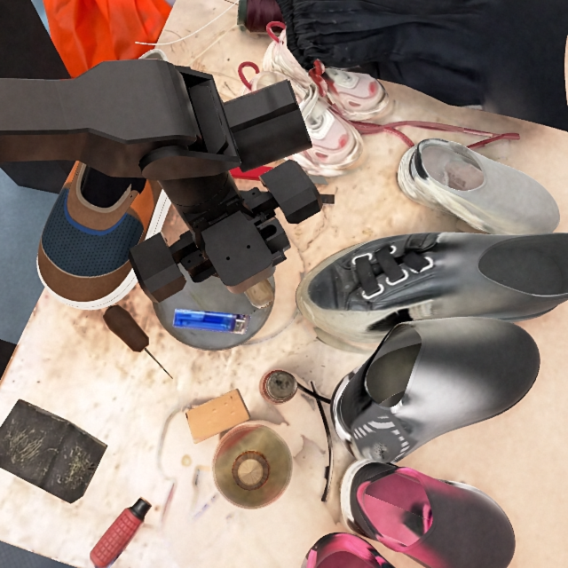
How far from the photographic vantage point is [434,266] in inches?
22.77

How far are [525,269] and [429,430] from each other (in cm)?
22.3

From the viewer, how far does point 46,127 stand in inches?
13.62

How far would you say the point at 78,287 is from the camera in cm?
58.8

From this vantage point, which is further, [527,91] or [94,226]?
[527,91]

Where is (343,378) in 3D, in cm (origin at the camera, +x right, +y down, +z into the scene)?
(6.5, 10.2, 62.3)

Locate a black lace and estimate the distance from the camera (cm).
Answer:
[319, 398], 62.2 cm

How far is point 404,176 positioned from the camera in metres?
0.674

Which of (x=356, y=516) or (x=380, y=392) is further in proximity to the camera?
(x=380, y=392)

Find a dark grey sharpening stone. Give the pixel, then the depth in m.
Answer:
[47, 453], 0.589 m

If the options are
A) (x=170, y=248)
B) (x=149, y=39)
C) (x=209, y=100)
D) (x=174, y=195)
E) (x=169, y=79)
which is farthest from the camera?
(x=149, y=39)

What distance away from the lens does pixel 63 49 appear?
1.140m

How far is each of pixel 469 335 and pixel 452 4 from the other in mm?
380

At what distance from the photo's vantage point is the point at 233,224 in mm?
496

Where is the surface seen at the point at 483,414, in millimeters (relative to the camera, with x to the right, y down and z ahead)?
(200, 130, 579)

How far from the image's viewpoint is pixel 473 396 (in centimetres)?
55.6

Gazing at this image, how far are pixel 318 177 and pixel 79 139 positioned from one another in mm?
362

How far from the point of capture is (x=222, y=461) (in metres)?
0.486

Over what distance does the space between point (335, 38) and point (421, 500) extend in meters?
0.496
